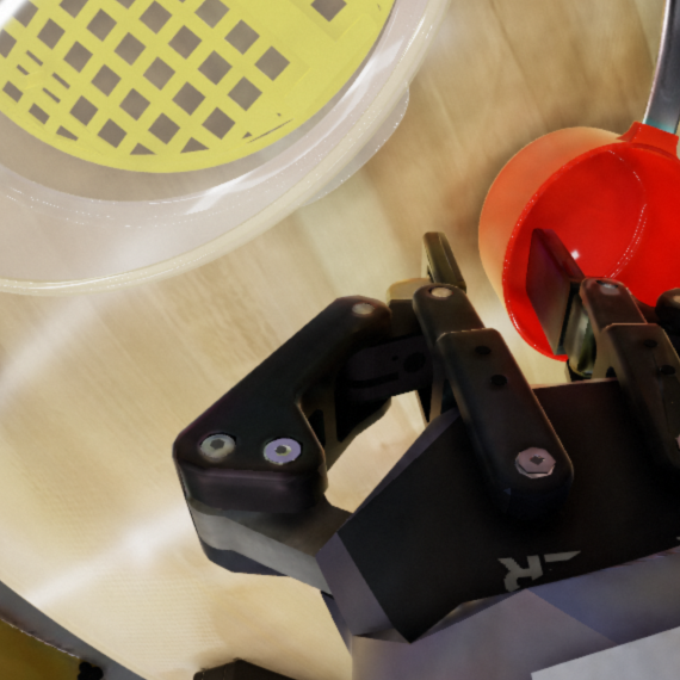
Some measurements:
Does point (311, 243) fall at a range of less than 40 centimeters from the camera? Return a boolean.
True
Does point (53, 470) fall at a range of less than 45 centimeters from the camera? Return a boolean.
True
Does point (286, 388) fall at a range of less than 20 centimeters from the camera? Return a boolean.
True
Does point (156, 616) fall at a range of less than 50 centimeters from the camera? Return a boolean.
True
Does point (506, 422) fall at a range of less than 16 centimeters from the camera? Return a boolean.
True
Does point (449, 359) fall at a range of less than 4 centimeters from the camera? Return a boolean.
False
